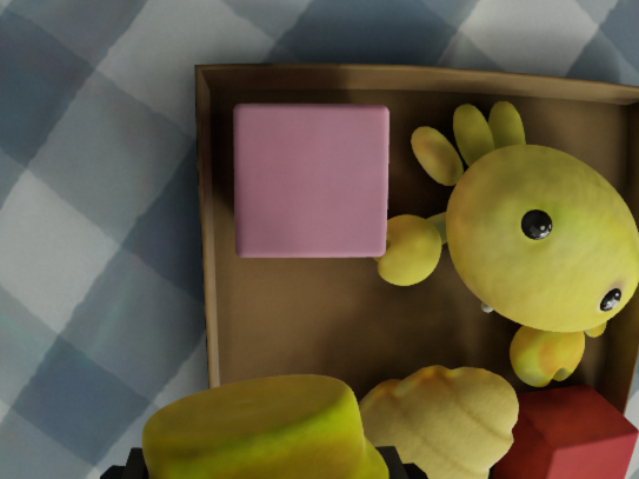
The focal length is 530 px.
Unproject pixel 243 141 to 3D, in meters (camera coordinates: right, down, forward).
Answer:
(-0.023, -0.030, 0.160)

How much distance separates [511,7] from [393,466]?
7.60 inches

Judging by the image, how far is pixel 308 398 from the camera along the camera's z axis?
4.73 inches

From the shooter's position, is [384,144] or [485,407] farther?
[485,407]

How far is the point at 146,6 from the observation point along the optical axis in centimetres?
19.5

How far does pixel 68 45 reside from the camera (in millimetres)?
194

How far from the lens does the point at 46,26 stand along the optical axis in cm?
19.1

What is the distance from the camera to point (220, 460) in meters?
0.098

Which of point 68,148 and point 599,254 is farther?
point 68,148

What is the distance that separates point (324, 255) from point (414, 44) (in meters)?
0.103

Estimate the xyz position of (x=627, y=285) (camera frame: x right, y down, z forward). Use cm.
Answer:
(12.2, 1.7, 18.7)

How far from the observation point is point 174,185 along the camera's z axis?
212mm

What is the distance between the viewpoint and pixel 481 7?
0.212 meters

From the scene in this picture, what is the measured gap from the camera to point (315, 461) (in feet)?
0.339

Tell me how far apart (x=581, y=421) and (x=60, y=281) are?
0.798ft

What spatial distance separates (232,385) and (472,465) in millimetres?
116

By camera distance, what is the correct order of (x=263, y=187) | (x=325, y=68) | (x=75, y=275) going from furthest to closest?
(x=75, y=275) > (x=325, y=68) > (x=263, y=187)
